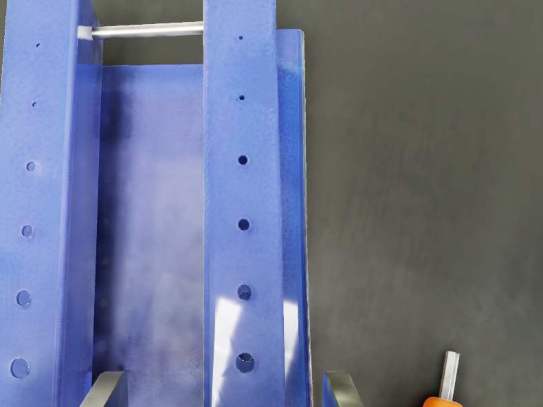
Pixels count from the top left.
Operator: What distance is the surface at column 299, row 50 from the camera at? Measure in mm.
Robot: 241
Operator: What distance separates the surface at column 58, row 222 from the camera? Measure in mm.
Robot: 177
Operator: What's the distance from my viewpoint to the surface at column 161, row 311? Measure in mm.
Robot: 251
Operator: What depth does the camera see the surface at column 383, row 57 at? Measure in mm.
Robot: 280
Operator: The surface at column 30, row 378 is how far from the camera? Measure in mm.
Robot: 168
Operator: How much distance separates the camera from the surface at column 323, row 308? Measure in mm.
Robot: 255
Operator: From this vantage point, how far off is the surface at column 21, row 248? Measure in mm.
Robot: 175
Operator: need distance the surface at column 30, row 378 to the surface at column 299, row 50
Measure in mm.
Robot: 164
